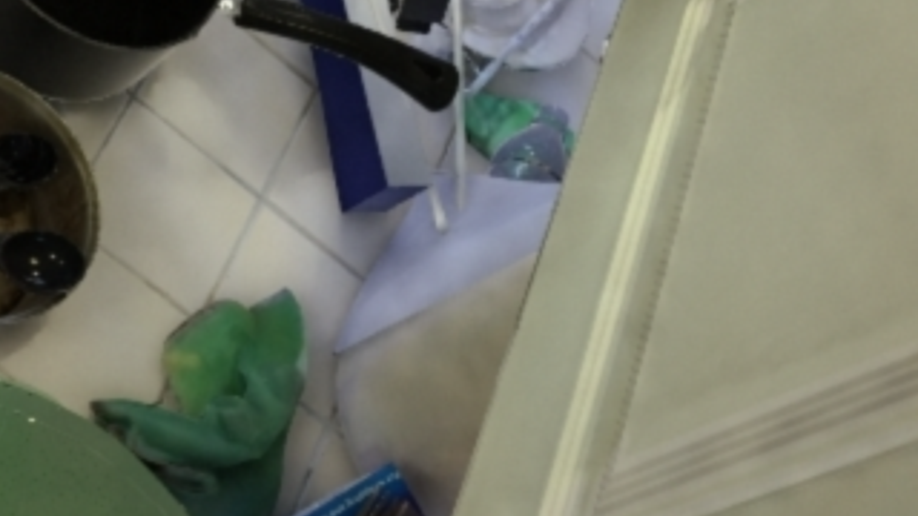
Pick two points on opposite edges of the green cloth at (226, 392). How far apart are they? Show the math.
Physical size ≈ 10.4 cm
Endpoints: (174, 330), (283, 460)
Size in pixels = √((283 − 174)² + (460 − 330)²) = 170 px
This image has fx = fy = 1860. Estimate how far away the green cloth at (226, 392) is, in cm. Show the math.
Depth = focal length × physical size ÷ size in pixels = 1860 × 10.4 ÷ 170 = 113.8 cm
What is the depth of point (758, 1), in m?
0.657
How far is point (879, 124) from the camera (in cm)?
53.7
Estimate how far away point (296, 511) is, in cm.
115.4
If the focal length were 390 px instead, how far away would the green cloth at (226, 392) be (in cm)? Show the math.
Depth = focal length × physical size ÷ size in pixels = 390 × 10.4 ÷ 170 = 23.9 cm
